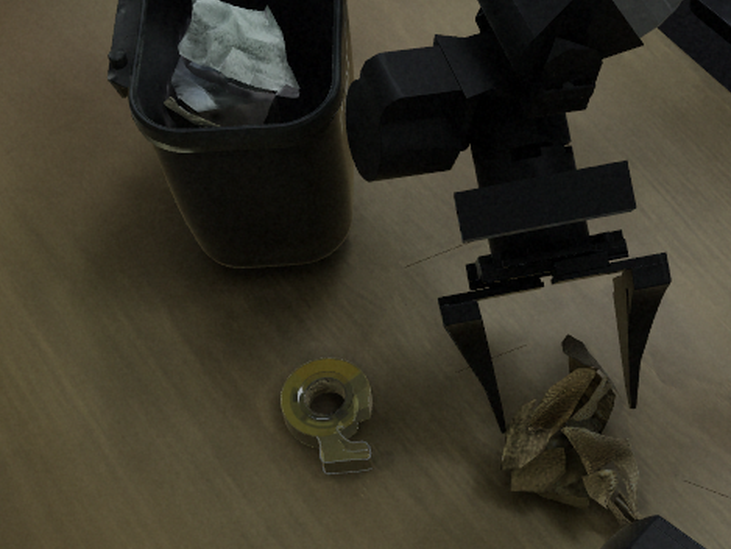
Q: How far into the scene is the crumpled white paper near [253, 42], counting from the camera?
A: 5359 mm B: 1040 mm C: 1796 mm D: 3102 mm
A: B: 1040 mm
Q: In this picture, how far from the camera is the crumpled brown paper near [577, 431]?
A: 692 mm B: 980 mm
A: B: 980 mm
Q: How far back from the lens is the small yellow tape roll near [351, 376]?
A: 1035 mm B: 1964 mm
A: A: 1035 mm
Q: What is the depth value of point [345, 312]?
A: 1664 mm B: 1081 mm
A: B: 1081 mm
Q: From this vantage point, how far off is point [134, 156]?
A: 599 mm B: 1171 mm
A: B: 1171 mm
